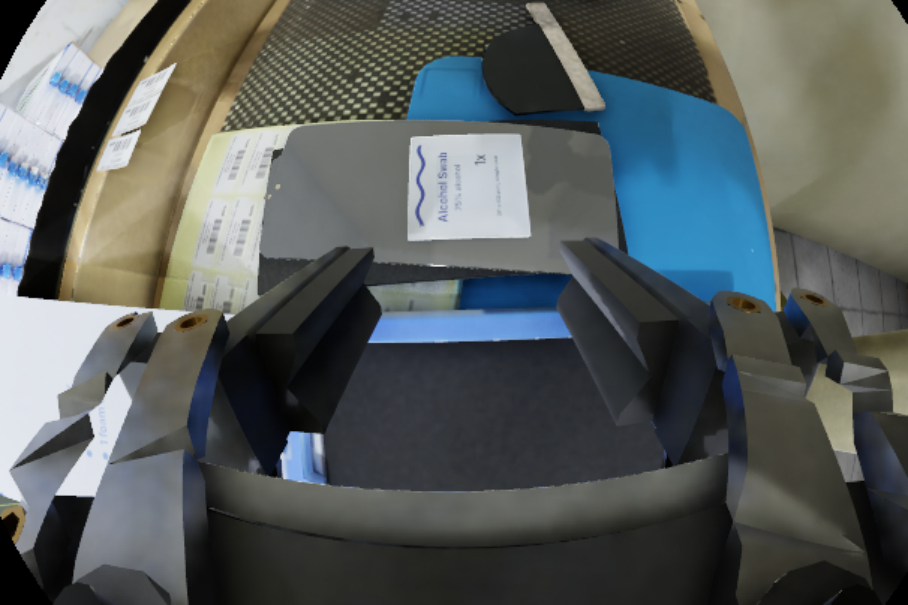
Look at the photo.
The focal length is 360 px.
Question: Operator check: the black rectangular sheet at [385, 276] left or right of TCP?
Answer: left

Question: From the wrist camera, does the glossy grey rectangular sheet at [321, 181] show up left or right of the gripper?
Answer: left

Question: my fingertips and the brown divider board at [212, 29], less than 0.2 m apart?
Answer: no

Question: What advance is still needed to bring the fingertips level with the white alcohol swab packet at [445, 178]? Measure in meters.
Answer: 0.055 m

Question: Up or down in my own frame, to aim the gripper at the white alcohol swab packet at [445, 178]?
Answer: up

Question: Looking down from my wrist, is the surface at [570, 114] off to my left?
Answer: no

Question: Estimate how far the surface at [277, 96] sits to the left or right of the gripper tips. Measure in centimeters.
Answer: 12.0 cm left

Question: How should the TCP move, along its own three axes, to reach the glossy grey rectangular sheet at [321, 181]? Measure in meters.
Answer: 0.069 m left, 0.027 m up and 0.059 m forward

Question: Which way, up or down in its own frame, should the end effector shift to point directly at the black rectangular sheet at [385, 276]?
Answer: down

